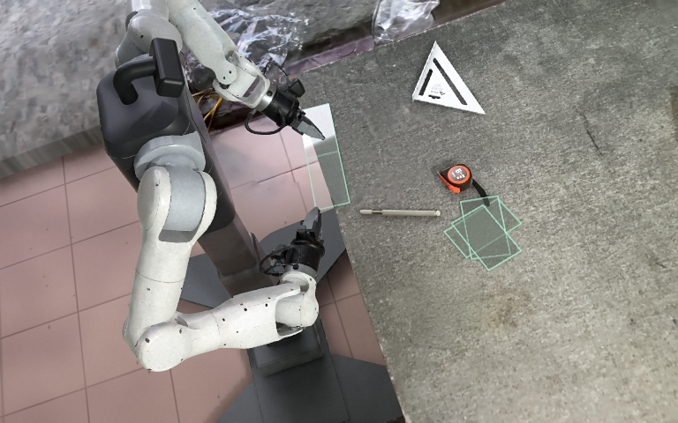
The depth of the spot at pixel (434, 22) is 3.10 meters.
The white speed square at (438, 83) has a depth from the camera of 1.93 meters.
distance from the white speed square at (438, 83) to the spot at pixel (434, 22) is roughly 1.26 meters
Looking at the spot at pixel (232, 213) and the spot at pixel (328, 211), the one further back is the spot at pixel (328, 211).
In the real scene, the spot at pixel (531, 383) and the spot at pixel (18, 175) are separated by 2.40 meters, point to point.
